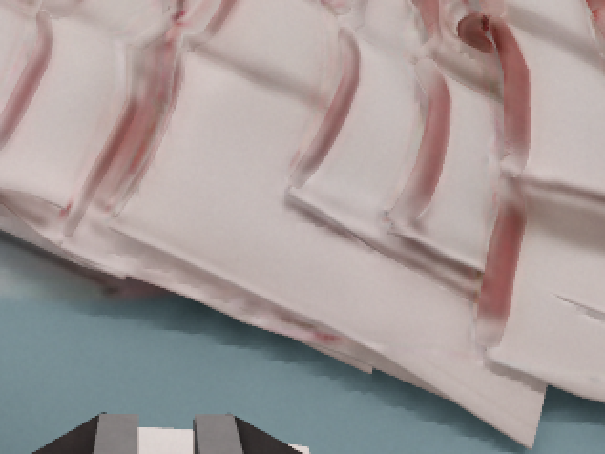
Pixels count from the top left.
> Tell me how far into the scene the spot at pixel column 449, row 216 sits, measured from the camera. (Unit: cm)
about 49.9 centimeters
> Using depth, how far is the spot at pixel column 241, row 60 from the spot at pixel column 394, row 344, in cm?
about 15.1 centimeters
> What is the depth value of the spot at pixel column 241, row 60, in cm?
about 51.4 centimeters
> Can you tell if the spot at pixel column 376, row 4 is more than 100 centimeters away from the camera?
no
